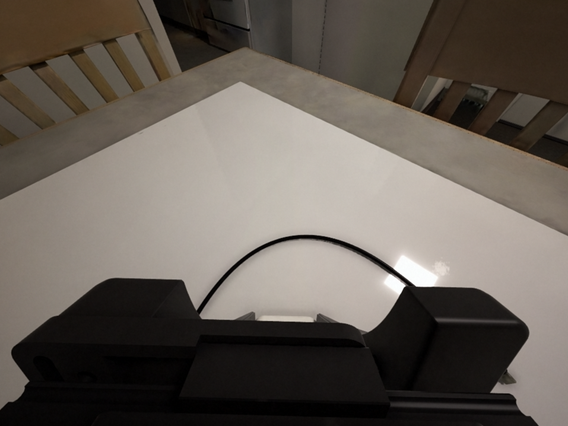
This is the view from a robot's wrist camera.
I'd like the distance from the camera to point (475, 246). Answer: 18.7 cm
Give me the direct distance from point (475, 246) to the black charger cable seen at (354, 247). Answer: 11.5 cm
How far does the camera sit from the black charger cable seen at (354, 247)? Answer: 18.6 cm
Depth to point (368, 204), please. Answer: 21.6 cm
